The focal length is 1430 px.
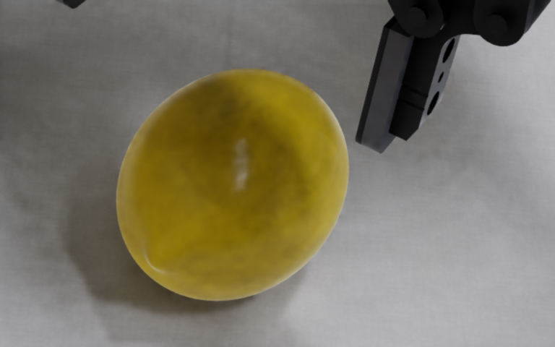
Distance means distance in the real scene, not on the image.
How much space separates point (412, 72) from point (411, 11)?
21mm

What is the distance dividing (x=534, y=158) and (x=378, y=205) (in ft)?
0.21

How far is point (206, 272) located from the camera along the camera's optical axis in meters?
0.38

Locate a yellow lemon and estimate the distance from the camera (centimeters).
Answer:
(263, 211), 38.0 centimeters

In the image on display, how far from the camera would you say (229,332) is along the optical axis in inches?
16.20

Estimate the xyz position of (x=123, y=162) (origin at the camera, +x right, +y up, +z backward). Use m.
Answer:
(-0.043, 0.003, -0.399)

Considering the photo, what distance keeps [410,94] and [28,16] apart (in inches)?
8.46

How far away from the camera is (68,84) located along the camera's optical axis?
19.15 inches

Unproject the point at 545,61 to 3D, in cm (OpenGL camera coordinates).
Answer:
(10.1, 4.2, -53.8)

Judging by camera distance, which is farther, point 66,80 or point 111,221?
point 66,80

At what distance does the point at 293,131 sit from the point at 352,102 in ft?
0.37

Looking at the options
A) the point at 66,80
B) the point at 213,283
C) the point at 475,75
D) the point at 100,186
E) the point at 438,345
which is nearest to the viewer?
the point at 213,283

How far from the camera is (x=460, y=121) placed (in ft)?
1.65

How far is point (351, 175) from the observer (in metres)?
0.47

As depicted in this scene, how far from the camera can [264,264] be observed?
0.39 metres

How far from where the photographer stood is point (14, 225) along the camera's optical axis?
43.2 cm

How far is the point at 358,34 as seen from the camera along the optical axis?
1.750 ft

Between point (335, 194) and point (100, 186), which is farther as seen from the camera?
point (100, 186)
